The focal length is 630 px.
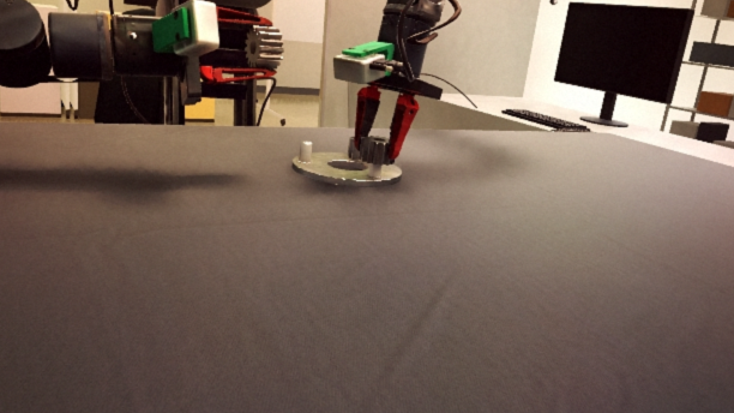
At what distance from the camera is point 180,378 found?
0.33 meters

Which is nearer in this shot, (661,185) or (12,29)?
(12,29)

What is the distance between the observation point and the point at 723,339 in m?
0.45

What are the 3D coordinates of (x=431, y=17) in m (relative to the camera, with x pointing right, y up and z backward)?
(0.071, 0.208, -0.692)

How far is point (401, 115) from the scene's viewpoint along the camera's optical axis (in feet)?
2.35

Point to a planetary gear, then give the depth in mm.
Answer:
(368,153), 720 mm

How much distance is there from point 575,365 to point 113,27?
48.6 cm

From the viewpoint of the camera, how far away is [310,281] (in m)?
0.46

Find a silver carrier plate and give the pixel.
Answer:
[323, 169]

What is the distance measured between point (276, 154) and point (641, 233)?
17.90 inches

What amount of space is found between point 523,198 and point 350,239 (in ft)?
0.96

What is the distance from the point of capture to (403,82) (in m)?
0.69

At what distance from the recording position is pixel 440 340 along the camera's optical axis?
0.40m

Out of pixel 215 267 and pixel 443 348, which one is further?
pixel 215 267

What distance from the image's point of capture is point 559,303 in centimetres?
47.5

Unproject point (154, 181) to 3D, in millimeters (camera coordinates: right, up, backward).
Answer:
(-220, 25, -652)

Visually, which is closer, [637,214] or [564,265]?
[564,265]

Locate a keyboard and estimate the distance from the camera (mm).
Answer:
(524, 114), 2498 mm

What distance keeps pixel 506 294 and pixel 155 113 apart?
73.67 inches

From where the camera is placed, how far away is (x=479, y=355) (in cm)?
38.5
